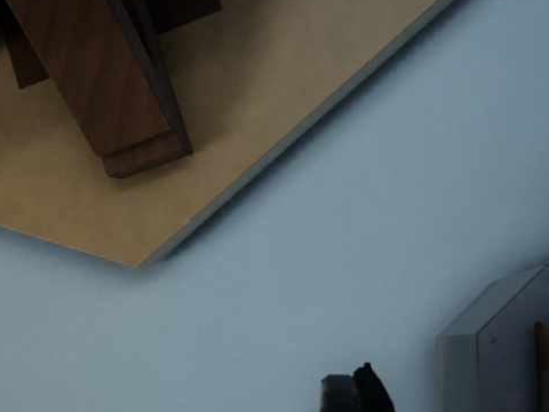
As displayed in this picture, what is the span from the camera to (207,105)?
14.7 centimetres

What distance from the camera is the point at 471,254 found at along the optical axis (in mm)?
150

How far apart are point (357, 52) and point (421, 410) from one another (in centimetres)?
7.3

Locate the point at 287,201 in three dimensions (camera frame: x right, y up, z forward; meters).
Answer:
(0.003, 0.001, 0.157)

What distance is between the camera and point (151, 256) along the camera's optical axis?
0.490ft

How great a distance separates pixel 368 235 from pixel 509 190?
0.095ft

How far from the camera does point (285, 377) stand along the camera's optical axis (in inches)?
6.14

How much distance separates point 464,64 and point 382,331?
0.185 feet

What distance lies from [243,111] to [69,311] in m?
0.061

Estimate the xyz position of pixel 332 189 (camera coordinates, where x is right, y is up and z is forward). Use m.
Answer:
(0.012, 0.003, 0.155)

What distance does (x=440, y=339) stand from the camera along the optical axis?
139 mm

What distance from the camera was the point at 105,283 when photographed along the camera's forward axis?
0.535 ft

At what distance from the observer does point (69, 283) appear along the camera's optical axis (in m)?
0.165

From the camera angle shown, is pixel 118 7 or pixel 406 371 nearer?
pixel 118 7

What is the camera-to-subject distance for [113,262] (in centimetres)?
16.3

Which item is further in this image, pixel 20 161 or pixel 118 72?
pixel 20 161

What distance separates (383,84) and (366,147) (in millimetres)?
13

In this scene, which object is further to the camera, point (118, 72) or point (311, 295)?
point (311, 295)

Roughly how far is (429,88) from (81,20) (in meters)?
0.070

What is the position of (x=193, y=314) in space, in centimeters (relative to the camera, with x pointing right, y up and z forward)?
(-1.7, -2.3, 16.0)

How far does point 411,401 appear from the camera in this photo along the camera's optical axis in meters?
0.151
